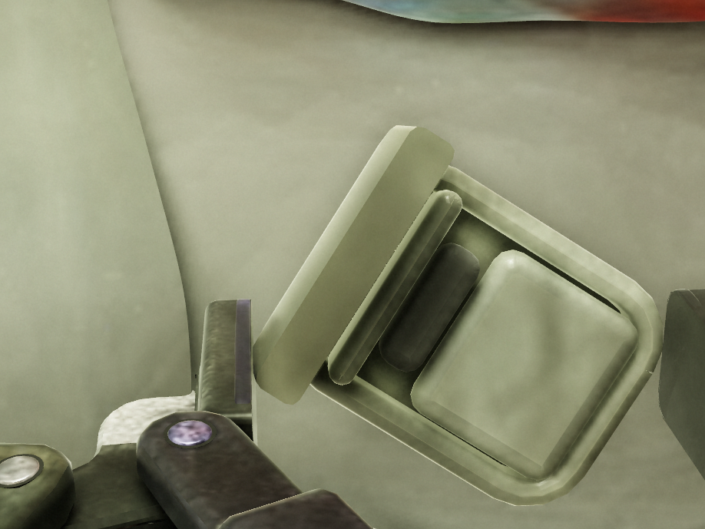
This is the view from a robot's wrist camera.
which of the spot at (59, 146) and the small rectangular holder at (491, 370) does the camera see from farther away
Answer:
spot at (59, 146)
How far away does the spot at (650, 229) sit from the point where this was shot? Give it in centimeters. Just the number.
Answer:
20.9
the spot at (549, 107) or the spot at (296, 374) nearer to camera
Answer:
spot at (296, 374)
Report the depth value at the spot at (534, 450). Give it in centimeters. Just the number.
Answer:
16.3
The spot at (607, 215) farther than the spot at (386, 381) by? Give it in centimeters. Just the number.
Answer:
4.0
